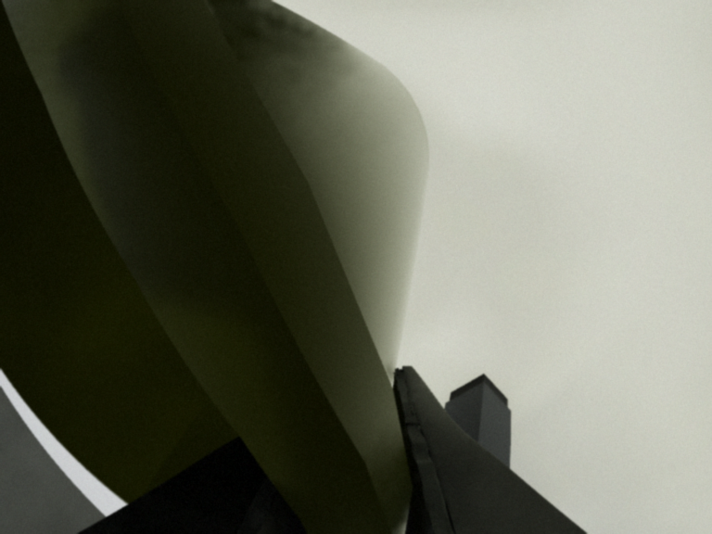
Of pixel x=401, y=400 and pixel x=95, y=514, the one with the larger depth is pixel x=95, y=514.
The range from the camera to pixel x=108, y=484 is 0.17 meters.
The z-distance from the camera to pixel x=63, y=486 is 0.48 meters.
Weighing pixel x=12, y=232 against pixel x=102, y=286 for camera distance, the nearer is pixel x=12, y=232.
